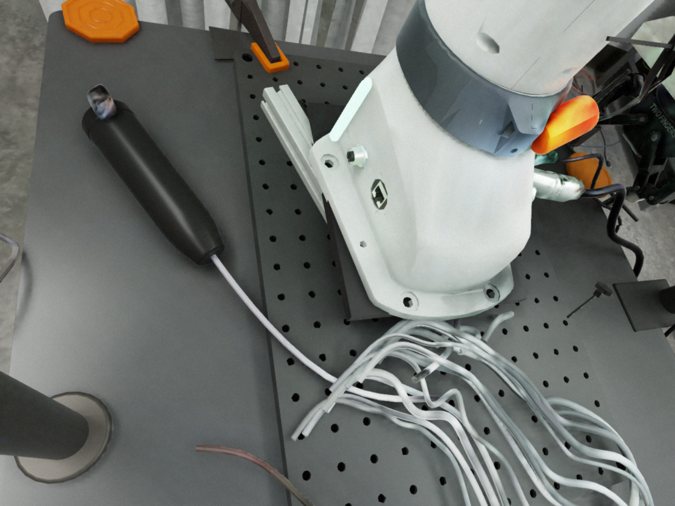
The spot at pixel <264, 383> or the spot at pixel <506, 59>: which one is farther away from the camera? The spot at pixel <264, 383>.
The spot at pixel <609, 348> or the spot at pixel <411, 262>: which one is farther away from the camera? The spot at pixel <609, 348>.
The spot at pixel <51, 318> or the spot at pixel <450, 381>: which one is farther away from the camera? The spot at pixel <450, 381>.
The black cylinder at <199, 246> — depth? Approximately 306 millimetres.
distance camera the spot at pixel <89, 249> Approximately 312 millimetres.
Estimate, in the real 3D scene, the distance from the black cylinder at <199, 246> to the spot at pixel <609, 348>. Approximately 415 millimetres.
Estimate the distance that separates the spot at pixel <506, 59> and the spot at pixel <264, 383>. Approximately 265 millimetres.
